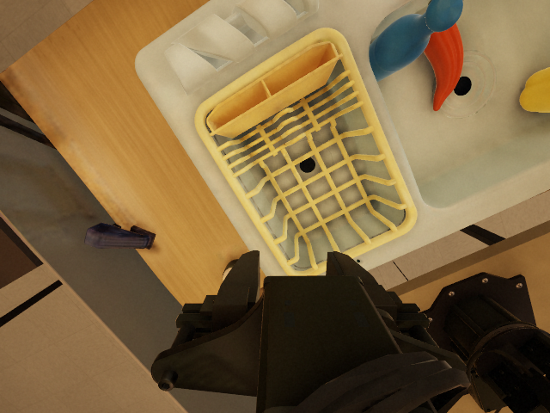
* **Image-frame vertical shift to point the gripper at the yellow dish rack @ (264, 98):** up
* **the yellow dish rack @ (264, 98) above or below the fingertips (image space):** above
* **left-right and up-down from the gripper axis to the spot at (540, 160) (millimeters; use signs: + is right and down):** 222, -54
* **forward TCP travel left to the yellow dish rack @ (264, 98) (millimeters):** 111
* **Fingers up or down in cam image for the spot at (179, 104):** up
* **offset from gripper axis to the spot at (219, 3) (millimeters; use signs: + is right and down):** -51, -167
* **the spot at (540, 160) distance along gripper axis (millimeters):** 85
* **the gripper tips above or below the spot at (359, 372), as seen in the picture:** above
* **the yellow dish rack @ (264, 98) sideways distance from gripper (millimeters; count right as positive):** -21
